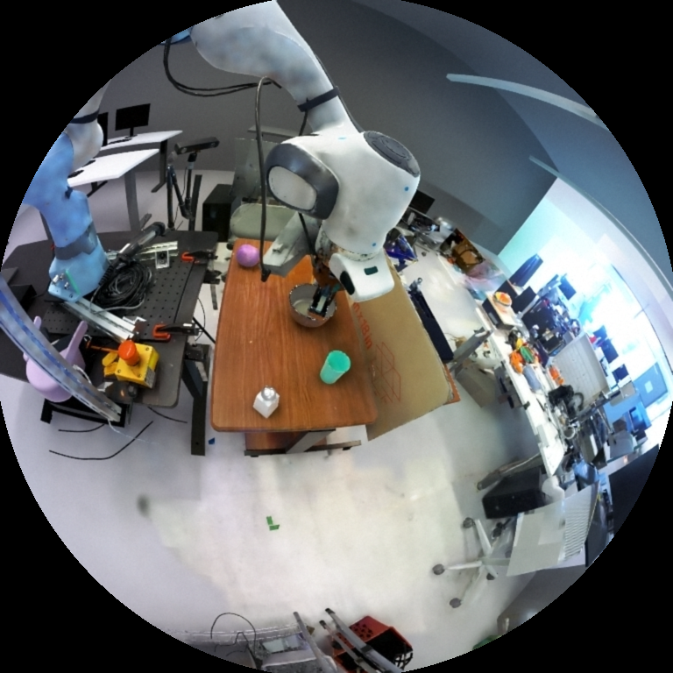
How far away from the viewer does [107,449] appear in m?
0.667

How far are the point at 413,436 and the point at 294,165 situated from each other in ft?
4.905

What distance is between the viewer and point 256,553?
697mm

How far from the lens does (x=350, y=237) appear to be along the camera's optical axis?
0.851 feet

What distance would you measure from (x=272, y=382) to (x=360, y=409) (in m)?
0.193

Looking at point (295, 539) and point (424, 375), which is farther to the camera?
point (295, 539)

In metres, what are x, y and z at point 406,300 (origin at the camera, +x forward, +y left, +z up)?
(0.517, -0.159, 0.083)

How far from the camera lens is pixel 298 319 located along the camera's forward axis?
0.545 m

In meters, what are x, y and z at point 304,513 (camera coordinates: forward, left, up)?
(0.892, 0.152, -0.842)

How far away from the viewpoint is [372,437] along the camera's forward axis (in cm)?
55.0

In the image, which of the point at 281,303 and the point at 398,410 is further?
the point at 281,303

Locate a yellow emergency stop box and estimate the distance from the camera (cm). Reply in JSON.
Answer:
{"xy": [135, 359], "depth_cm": 30.6}

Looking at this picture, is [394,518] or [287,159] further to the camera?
[394,518]

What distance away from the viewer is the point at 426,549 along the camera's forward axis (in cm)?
90.0

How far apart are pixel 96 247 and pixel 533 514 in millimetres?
1884

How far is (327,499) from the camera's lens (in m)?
0.969

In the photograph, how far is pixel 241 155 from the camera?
1094 millimetres

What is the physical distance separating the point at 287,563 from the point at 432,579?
34.67 inches

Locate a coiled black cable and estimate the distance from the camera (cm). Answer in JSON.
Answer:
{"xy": [127, 296], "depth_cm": 39.0}
